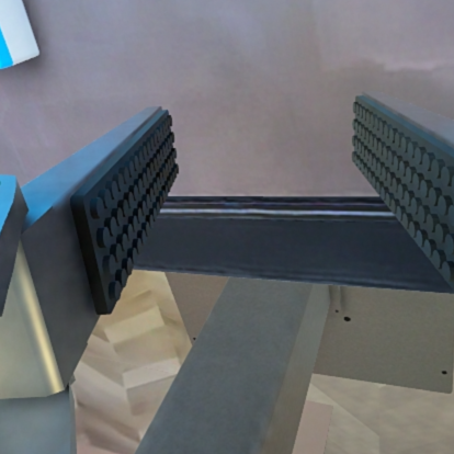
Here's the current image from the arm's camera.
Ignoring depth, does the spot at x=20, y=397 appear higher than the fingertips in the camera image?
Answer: No.
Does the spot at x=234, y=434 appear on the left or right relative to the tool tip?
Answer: That's left.
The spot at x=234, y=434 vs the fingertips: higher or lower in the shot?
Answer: In the shot, the spot at x=234, y=434 appears lower than the fingertips.
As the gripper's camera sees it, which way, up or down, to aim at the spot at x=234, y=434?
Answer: Down from the camera's view.
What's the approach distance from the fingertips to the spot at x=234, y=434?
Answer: Around 21.8 centimetres to go.
